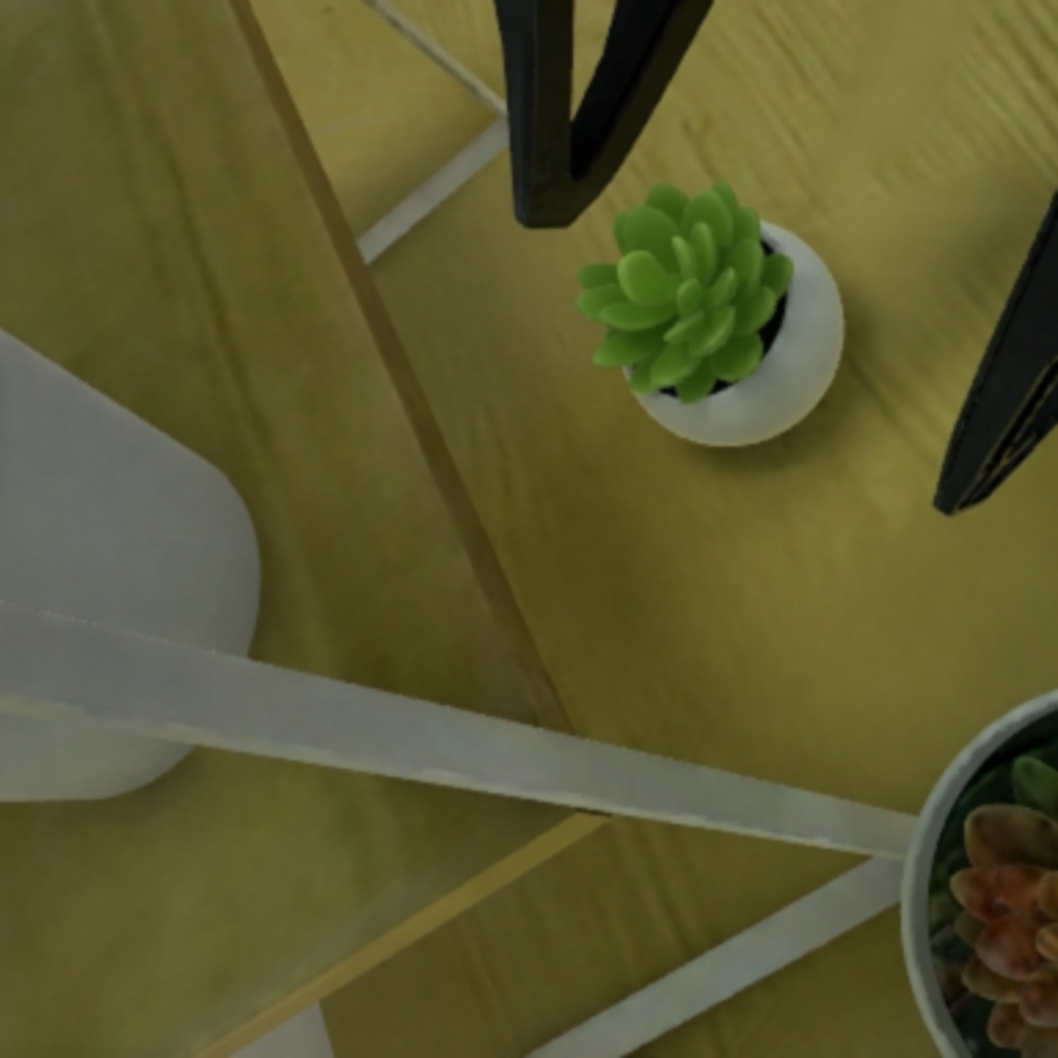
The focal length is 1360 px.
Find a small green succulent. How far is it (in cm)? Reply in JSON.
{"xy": [756, 345], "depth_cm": 34.3}
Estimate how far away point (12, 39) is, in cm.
35.6
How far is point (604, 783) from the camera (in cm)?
21.2
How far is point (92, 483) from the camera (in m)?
0.22
